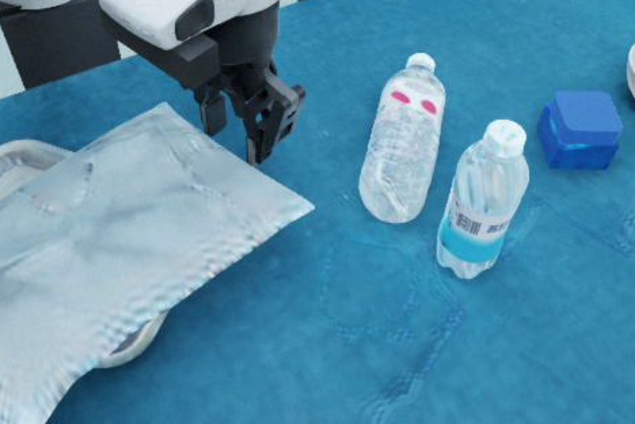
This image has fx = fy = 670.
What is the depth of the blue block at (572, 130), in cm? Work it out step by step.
Real span ≈ 9.1 cm
Endpoints: (537, 130), (621, 130)
Span in pixels = 621 - 537 = 84 px
Depth = focal length * real span / span in pixels = 670 * 9.1 / 84 = 72.6 cm
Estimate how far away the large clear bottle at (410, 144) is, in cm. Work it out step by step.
Real span ≈ 6.9 cm
Endpoints: (371, 134), (438, 152)
Span in pixels = sqrt((438 - 371)^2 + (152 - 134)^2) = 69 px
Depth = focal length * real span / span in pixels = 670 * 6.9 / 69 = 67.0 cm
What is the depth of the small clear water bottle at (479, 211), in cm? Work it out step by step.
Real span ≈ 5.3 cm
Endpoints: (447, 201), (510, 221)
Span in pixels = sqrt((510 - 447)^2 + (221 - 201)^2) = 66 px
Depth = focal length * real span / span in pixels = 670 * 5.3 / 66 = 53.8 cm
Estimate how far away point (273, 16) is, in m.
0.474
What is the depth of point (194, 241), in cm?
50.1
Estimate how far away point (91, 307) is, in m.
0.458
